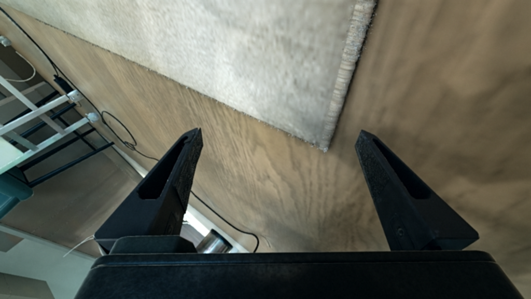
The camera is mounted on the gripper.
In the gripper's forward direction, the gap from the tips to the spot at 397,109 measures 0.6 in.
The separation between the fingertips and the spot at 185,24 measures 5.6 in.
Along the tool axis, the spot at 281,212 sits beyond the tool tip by 4.4 in.
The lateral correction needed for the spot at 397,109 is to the right.
